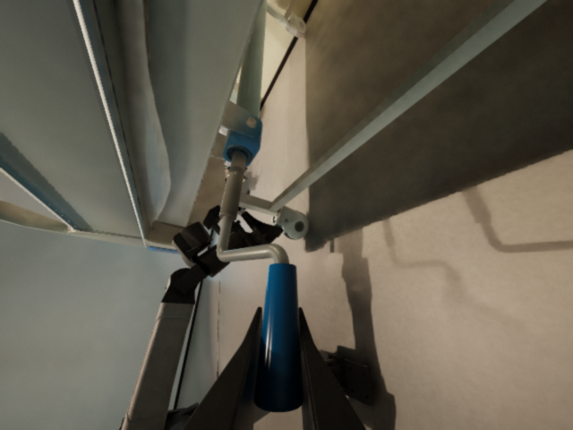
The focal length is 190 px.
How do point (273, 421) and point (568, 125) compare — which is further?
point (273, 421)

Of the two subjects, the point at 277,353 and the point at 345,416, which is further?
the point at 277,353

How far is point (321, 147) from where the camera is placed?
87.4 cm

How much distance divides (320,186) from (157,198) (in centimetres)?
61.4

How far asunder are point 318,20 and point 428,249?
1.715 m

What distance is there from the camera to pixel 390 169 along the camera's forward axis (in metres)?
0.531

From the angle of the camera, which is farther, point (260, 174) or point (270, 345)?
point (260, 174)

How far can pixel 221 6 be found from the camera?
5.28 inches

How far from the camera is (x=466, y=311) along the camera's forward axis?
1.083 ft

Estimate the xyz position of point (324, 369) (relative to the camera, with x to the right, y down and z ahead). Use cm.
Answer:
(1.9, 7.5, 9.2)

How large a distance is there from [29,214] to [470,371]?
2.912ft

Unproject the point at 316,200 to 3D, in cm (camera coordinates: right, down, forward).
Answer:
(12.8, -6.3, 80.6)

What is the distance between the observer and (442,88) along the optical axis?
0.462 m

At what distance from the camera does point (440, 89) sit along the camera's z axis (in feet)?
1.526

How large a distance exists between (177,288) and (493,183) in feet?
1.998

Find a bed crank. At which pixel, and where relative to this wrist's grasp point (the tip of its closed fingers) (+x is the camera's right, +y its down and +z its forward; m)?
(280, 295), offset (0.000, -0.021, -0.019)

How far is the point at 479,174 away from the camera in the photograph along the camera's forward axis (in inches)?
14.23

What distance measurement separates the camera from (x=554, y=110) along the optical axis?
0.986 feet
